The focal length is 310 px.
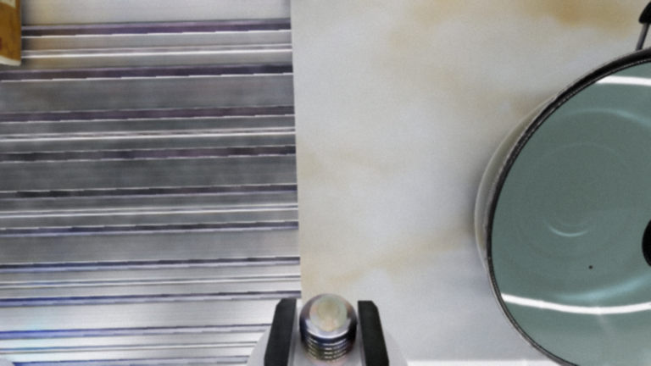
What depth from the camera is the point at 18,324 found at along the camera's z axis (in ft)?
1.154

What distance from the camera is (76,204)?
12.93 inches

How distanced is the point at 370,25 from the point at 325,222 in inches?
7.85

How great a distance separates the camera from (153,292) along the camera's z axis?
0.346m

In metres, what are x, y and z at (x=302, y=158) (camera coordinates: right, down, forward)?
(-0.024, -0.025, 0.321)

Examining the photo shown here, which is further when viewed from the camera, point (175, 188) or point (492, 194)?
point (175, 188)

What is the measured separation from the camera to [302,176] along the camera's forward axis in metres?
0.324

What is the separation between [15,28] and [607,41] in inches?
21.93

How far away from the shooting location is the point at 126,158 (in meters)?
0.330

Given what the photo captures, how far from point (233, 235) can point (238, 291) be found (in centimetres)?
6.5

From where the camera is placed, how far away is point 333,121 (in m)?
0.314

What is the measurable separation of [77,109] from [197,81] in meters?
0.124

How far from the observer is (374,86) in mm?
309

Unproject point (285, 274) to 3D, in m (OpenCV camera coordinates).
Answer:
(-0.044, 0.101, 0.344)

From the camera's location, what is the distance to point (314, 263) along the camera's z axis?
341mm

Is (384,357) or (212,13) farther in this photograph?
(212,13)

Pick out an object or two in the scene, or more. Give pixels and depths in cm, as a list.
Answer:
- pot [481, 232]: 27.5 cm

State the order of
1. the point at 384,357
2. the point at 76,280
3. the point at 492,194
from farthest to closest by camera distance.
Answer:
1. the point at 76,280
2. the point at 492,194
3. the point at 384,357
